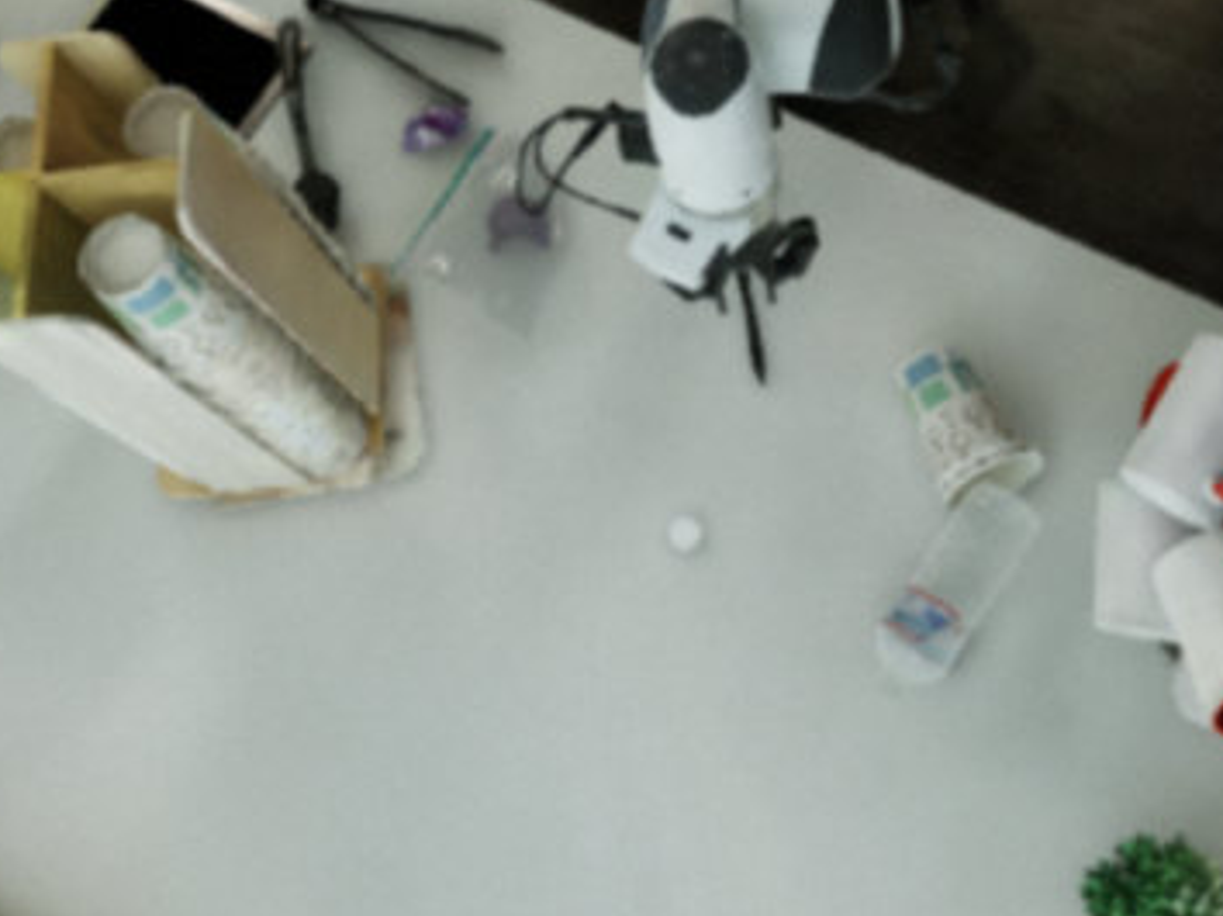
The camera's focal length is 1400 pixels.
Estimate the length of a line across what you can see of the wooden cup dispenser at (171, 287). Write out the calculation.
Real size ≈ 22.4 cm
Edge pixels: (72, 407), (262, 179)
Size in pixels = √((262 − 72)² + (407 − 179)²) = 297 px
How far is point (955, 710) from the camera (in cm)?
117.6
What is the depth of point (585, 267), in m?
1.373
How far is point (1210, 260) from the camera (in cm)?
214.2
